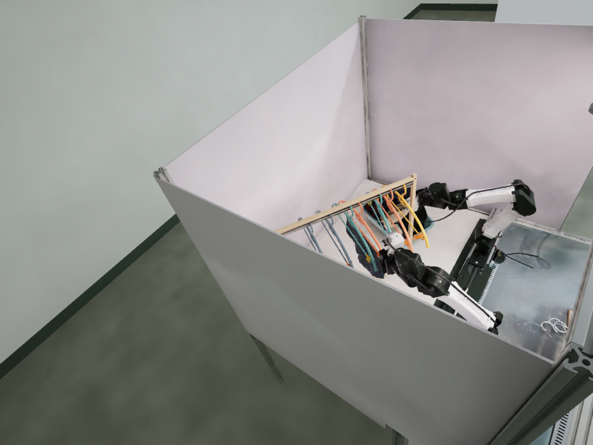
**Looking at this photo, is the surface at (580, 276) or the wooden clothes rack located at (372, 197) farther from where the picture was taken?**
The surface at (580, 276).

**What's the distance from my viewpoint to the surface at (377, 276) in m?**
Around 1.44 metres.

**What is the direct line distance between the surface at (486, 307) and the surface at (468, 309) in m?**
Around 0.59 metres.

**Can you measure the wooden clothes rack located at (372, 197) to the yellow hanger located at (401, 201) in m?**
Around 0.16 metres.

**I want to know how far the surface at (546, 326) is from the surface at (377, 276). [m]**
Around 0.71 metres.

**Need depth of the surface at (468, 309) from the camera. [m]**
Around 1.04 metres.

**Who is nearer to the camera, the yellow hanger located at (401, 201) or the surface at (458, 290)?**
The surface at (458, 290).

